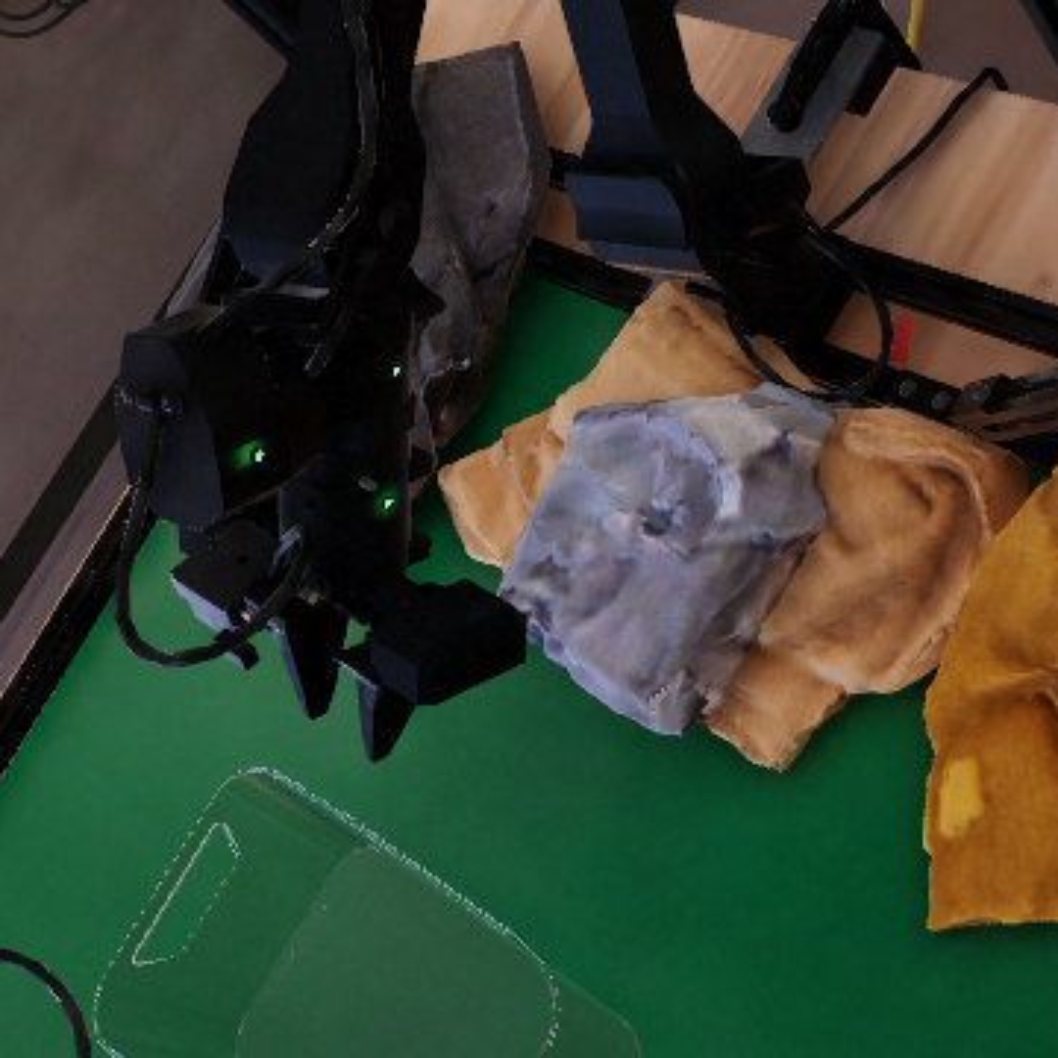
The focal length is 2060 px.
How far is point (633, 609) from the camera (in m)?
1.016
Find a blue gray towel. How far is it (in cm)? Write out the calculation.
Location: (736, 518)
Edge pixels: (596, 697), (733, 394)
Size in pixels = √((733 − 596)² + (697 − 394)²) = 333 px
Actual size ≈ 16.6 cm
Depth = focal length × actual size / size in pixels = 2060 × 16.6 / 333 = 102.7 cm
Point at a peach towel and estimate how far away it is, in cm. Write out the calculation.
Location: (841, 615)
Edge pixels: (804, 746), (943, 426)
Size in pixels = √((943 − 804)² + (746 − 426)²) = 349 px
Actual size ≈ 17.0 cm
Depth = focal length × actual size / size in pixels = 2060 × 17.0 / 349 = 100.3 cm
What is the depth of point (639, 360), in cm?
108.2
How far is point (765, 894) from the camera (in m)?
0.997
